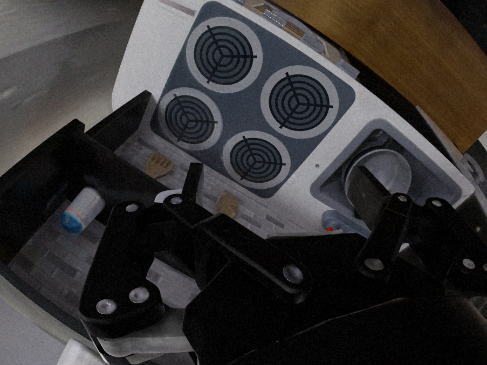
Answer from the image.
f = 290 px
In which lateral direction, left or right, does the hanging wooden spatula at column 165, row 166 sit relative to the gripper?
Left.
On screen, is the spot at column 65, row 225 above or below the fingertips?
Below.
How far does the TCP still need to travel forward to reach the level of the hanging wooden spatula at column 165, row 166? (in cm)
27.6 centimetres.
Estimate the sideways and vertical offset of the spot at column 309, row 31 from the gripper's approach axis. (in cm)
Right 11.9 centimetres, up 9.8 centimetres.
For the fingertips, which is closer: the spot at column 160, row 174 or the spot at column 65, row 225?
The spot at column 65, row 225.
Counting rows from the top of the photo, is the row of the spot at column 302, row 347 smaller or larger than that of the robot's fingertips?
Larger.
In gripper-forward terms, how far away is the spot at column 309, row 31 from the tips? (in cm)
34.8 centimetres.
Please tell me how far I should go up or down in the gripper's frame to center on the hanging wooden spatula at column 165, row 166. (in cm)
Down 12.4 centimetres.
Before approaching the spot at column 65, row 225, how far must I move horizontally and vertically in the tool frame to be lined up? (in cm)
Left 20.7 centimetres, down 10.0 centimetres.
